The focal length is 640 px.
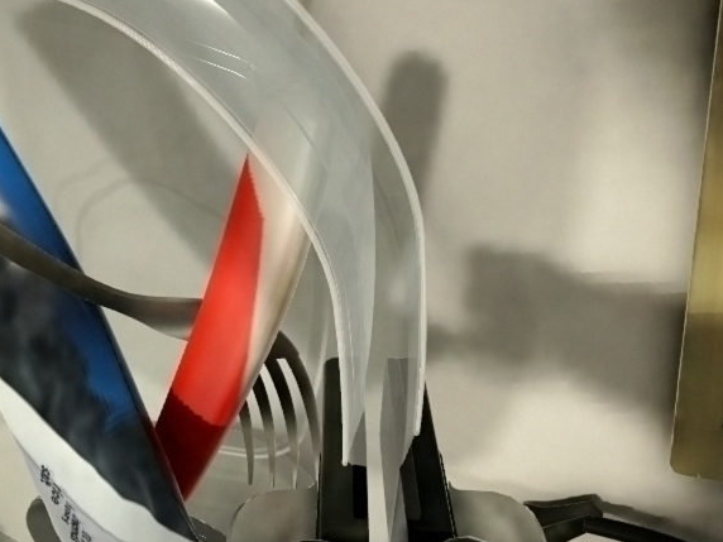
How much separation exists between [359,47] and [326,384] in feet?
0.261

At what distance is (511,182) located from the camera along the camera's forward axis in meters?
0.149

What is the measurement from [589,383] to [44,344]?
13.3 cm

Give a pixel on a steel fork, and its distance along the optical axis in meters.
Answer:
(139, 307), 0.123 meters

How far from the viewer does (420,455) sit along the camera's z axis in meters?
0.093

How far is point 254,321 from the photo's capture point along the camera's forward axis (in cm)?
11.8

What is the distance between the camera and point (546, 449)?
0.190m

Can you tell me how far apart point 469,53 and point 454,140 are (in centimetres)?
2.0

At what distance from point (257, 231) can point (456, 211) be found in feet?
0.203

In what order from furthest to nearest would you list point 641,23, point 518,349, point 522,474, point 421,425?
1. point 522,474
2. point 518,349
3. point 641,23
4. point 421,425

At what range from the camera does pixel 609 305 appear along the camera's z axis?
156mm

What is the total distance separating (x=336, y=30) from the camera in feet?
0.477

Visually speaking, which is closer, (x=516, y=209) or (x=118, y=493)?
(x=118, y=493)

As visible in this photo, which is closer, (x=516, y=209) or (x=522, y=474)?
(x=516, y=209)

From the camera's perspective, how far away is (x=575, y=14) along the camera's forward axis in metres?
0.126

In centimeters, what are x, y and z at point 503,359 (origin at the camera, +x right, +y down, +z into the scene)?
(3.9, 2.4, 17.8)

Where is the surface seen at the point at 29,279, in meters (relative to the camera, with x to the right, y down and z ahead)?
(-0.069, 0.002, 0.130)

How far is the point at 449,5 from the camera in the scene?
0.134 m
